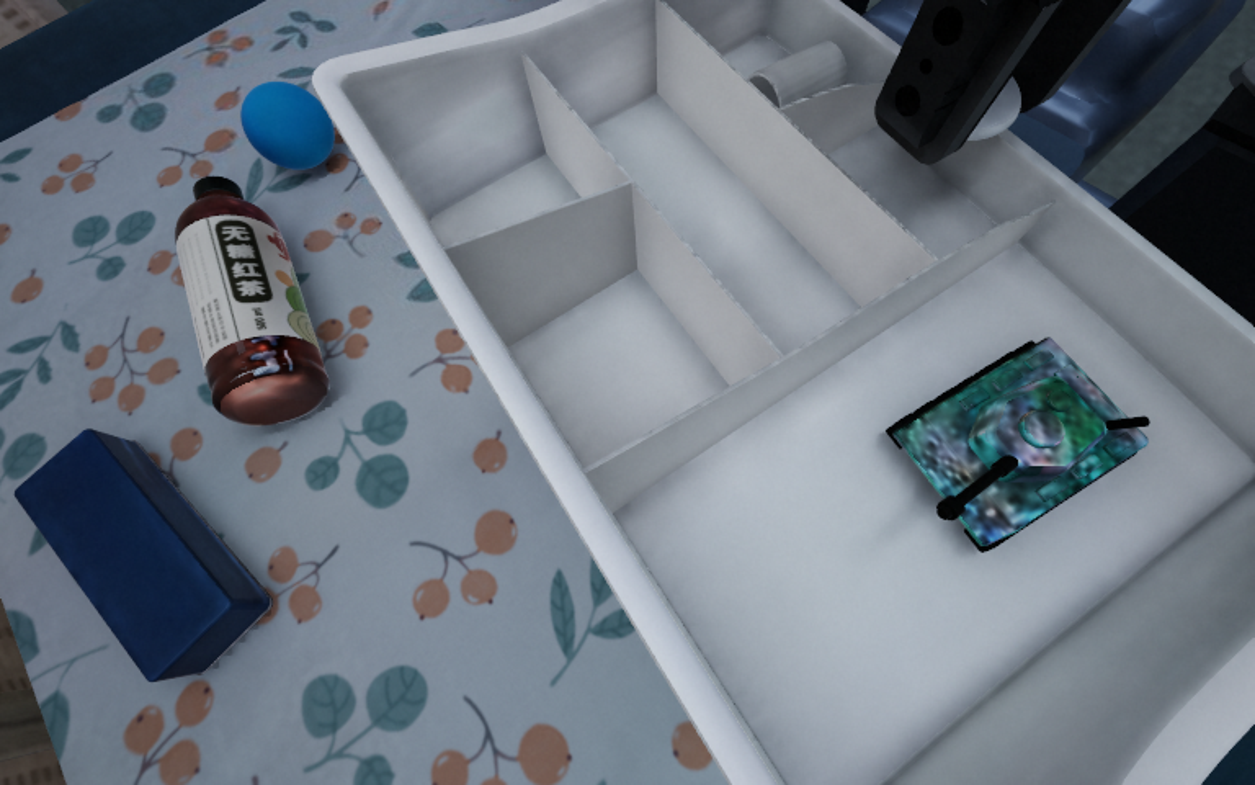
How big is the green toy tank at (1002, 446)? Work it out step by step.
Physical size ≈ 4.6 cm
Opposite edges: (936, 490), (1096, 385)
Size in pixels = √((1096 - 936)² + (490 - 385)²) = 191 px
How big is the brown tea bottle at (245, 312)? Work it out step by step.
Physical size ≈ 17.1 cm
Opposite edges: (208, 191), (280, 423)
Size in pixels = √((280 - 208)² + (423 - 191)²) = 243 px
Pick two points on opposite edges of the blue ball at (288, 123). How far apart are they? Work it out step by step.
Physical size ≈ 6.2 cm
Opposite edges: (259, 153), (315, 97)
Size in pixels = √((315 - 259)² + (153 - 97)²) = 79 px
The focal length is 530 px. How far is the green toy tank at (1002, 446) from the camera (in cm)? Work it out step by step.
Depth = focal length × physical size / size in pixels = 530 × 4.6 / 191 = 12.8 cm
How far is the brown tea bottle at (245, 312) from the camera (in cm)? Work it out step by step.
Depth = focal length × physical size / size in pixels = 530 × 17.1 / 243 = 37.3 cm
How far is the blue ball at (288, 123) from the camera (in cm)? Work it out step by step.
Depth = focal length × physical size / size in pixels = 530 × 6.2 / 79 = 41.6 cm
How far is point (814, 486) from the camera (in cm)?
14.0
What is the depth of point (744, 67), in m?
0.193
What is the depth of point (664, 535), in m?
0.138
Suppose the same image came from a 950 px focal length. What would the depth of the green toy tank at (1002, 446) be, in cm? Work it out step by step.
Depth = focal length × physical size / size in pixels = 950 × 4.6 / 191 = 22.9 cm
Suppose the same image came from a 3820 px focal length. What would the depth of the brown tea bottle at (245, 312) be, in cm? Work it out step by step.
Depth = focal length × physical size / size in pixels = 3820 × 17.1 / 243 = 268.8 cm
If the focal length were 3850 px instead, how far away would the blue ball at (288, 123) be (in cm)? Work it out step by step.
Depth = focal length × physical size / size in pixels = 3850 × 6.2 / 79 = 302.2 cm
